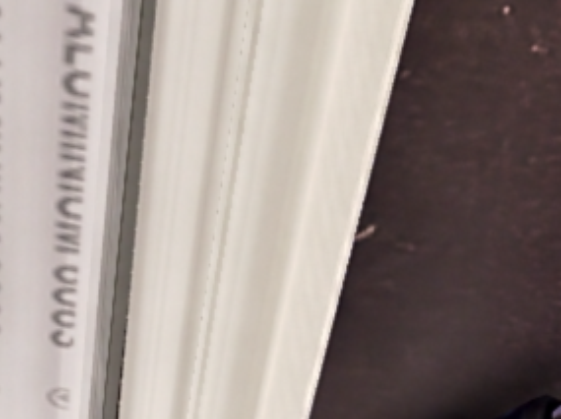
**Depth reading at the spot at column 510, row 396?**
45.6cm

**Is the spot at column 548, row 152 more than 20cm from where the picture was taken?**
Yes

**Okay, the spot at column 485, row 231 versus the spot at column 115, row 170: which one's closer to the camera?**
The spot at column 115, row 170

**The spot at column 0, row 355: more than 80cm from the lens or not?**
No

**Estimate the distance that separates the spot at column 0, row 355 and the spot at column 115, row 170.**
7.0cm

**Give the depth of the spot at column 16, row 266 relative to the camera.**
36.2cm

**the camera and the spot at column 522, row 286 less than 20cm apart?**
No

